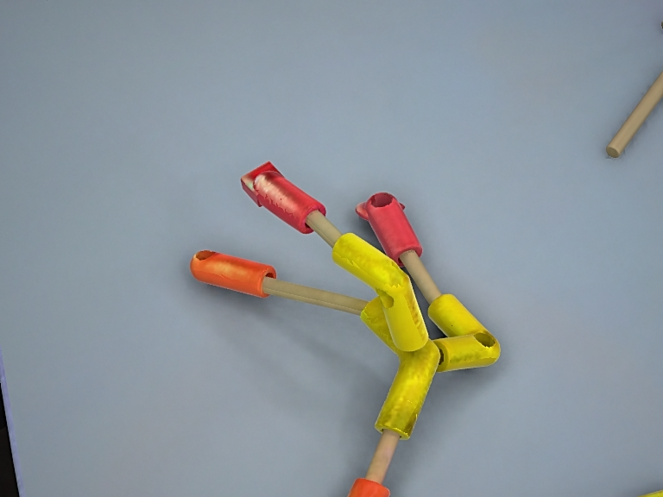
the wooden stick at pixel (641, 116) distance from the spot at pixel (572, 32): 4 cm.
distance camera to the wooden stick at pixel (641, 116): 68 cm.
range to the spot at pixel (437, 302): 63 cm.
